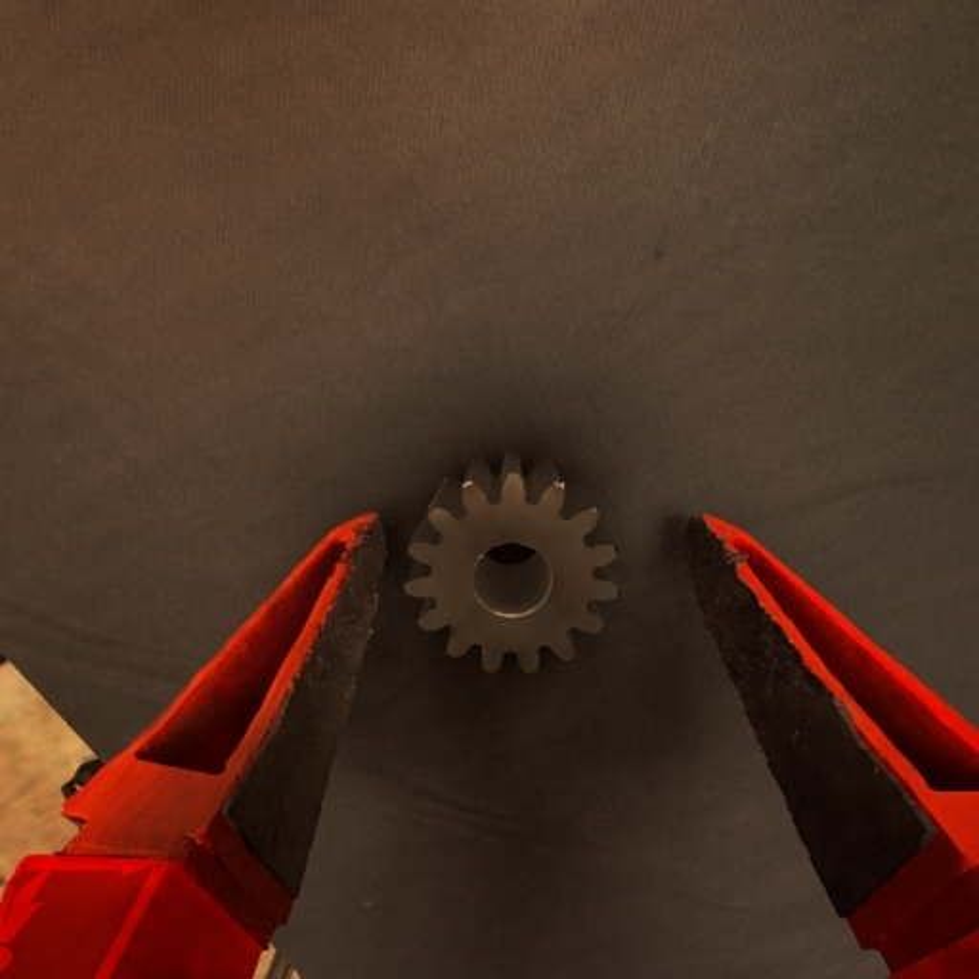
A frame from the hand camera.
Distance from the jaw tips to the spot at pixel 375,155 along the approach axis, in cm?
Approx. 4.1 centimeters.
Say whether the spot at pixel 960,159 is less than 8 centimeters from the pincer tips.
No
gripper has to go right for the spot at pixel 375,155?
No
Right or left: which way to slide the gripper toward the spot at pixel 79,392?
Left.
